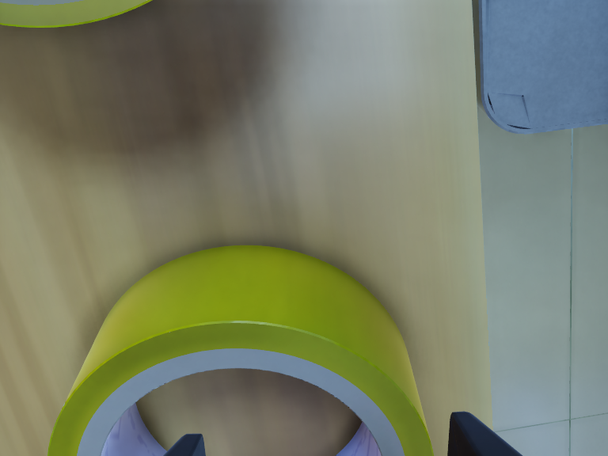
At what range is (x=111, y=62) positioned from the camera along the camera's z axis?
0.176 metres

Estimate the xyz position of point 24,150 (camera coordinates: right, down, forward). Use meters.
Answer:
(-0.076, -0.021, 0.185)

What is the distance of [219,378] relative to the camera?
21.6 cm

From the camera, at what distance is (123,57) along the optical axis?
175mm

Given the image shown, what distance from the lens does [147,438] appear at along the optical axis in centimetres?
22.1

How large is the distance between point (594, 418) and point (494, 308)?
29.4 cm

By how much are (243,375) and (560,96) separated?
582 millimetres

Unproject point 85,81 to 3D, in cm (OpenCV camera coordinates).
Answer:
(-5.7, -3.8, 17.8)

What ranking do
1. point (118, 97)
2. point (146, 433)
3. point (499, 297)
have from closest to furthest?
point (118, 97)
point (146, 433)
point (499, 297)

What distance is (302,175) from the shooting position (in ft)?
0.620

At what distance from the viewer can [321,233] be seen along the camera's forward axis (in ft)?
0.643

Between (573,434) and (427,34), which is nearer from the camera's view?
(427,34)

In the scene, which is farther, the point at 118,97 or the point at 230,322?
the point at 118,97

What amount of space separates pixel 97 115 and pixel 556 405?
3.732 feet

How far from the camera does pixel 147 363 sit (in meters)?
0.163

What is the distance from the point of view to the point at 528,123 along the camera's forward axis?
704 mm
